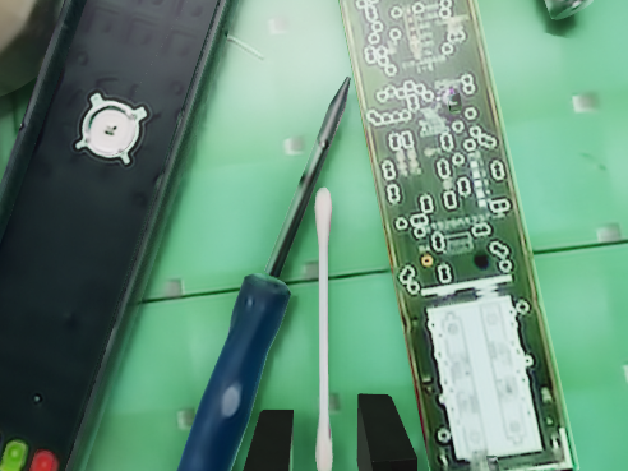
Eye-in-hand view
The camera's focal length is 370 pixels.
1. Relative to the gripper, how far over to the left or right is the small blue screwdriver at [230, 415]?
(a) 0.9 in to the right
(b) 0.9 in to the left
(b) 0.9 in to the left
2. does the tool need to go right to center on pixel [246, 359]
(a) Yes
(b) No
(b) No
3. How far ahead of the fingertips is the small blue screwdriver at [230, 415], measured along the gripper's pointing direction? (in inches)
0.4 in
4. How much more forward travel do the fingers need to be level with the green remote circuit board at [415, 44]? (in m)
0.021 m
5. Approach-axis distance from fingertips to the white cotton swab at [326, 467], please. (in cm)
1.2 cm
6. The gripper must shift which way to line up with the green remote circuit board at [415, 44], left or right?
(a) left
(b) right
(b) right
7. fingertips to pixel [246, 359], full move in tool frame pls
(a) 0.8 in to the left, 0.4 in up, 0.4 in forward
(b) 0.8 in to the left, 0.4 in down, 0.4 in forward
(a) 0.8 in to the left, 0.4 in up, 0.4 in forward
